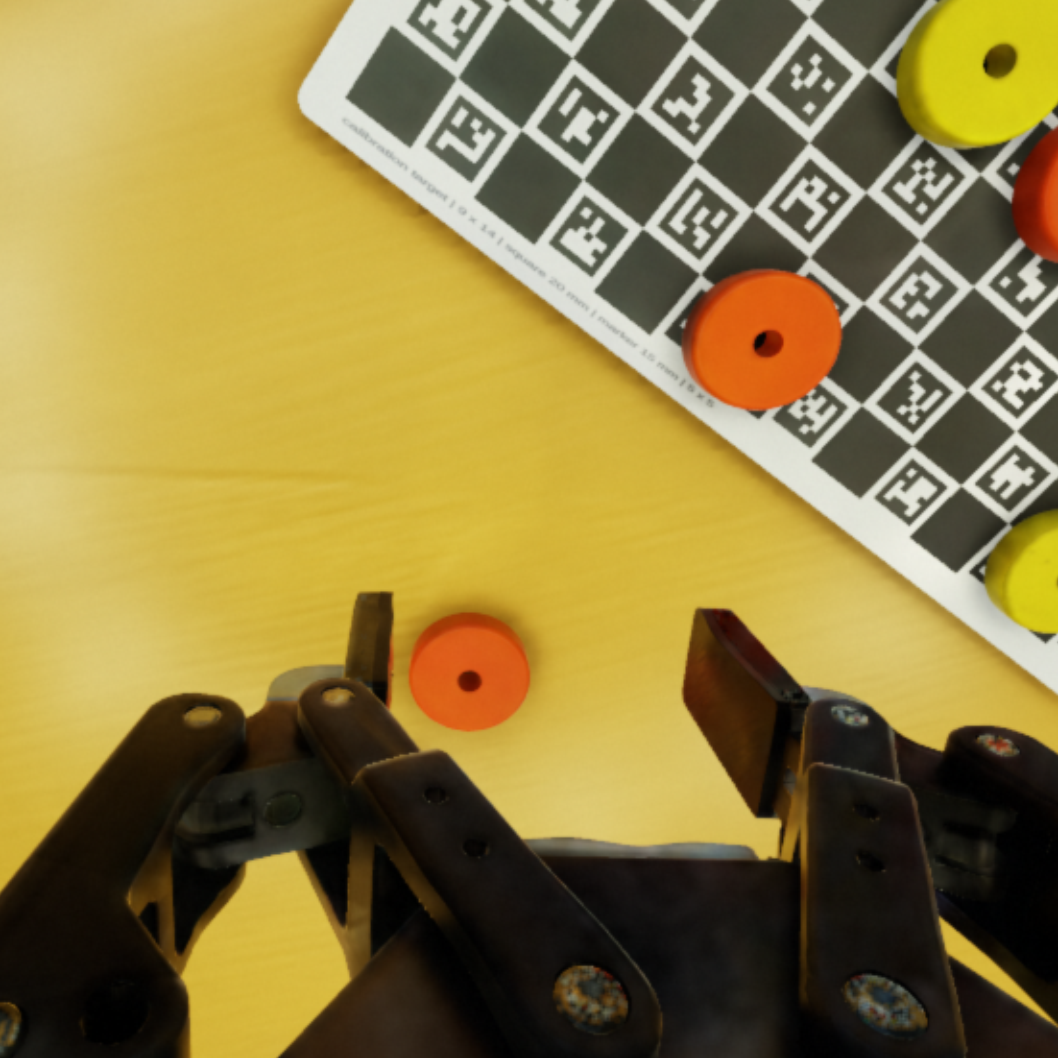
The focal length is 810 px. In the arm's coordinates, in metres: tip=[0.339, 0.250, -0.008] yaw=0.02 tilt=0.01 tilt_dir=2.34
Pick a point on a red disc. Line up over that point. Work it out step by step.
Red disc: pixel (486, 686)
Where the gripper would land: (499, 518)
Gap right in the picture ≈ -0.001 m
Gap up in the picture ≈ -0.050 m
Picture right, in the arm's axes = (cos(yaw), sin(yaw)) = (cos(0.02), sin(0.02)) = (1.000, 0.020)
Picture up, in the arm's axes = (-sin(yaw), cos(yaw)) = (-0.020, 1.000)
Move = gap right · picture right + gap up · picture up = -0.001 · (1.000, 0.020) + (-0.050) · (-0.020, 1.000) = (0.000, -0.050) m
Target = tip + move = (0.339, 0.250) + (0.000, -0.050) = (0.339, 0.200) m
Length of the move = √(0.000² + (-0.050)²) = 0.050 m
Lined up before the move (within 0.02 m)? 0.050 ≥ 0.02, so no
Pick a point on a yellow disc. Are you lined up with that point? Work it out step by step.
Yellow disc: pixel (1041, 31)
Where the gripper would land: (499, 518)
Gap right in the picture ≈ 0.111 m
Gap up in the picture ≈ 0.132 m
Picture right, in the arm's axes = (cos(yaw), sin(yaw)) = (cos(0.02), sin(0.02)) = (1.000, 0.020)
Picture up, in the arm's axes = (-sin(yaw), cos(yaw)) = (-0.020, 1.000)
Move = gap right · picture right + gap up · picture up = 0.111 · (1.000, 0.020) + 0.132 · (-0.020, 1.000) = (0.108, 0.134) m
Target = tip + move = (0.339, 0.250) + (0.108, 0.134) = (0.447, 0.384) m
Length of the move = √(0.108² + 0.134²) = 0.172 m
Lined up (within 0.02 m)? 0.172 ≥ 0.02, so no
